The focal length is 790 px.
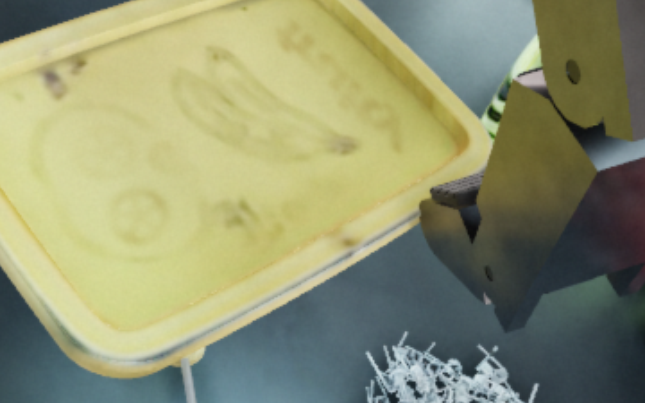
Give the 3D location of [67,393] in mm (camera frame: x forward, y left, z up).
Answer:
(218, 74, -55)

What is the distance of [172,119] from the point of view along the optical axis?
0.542 feet

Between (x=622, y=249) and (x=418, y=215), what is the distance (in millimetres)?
51

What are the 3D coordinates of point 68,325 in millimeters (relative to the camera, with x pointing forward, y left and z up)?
(127, 43, -21)

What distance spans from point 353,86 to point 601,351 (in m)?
0.16

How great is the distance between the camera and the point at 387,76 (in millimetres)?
197

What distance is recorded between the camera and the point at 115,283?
0.455 feet

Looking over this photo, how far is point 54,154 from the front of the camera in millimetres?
149

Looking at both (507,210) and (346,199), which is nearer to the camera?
(507,210)

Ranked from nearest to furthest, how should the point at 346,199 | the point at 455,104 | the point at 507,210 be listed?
the point at 507,210, the point at 346,199, the point at 455,104

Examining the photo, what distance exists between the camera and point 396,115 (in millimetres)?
190

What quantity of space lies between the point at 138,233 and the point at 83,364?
0.091ft

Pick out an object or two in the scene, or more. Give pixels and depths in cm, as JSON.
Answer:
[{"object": "yellow tray", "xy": [172, 212], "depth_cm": 15.2}]

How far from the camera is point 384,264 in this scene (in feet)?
0.94

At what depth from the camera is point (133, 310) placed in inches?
5.39

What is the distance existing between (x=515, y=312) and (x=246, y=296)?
4.6 cm

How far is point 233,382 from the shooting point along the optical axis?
238 mm
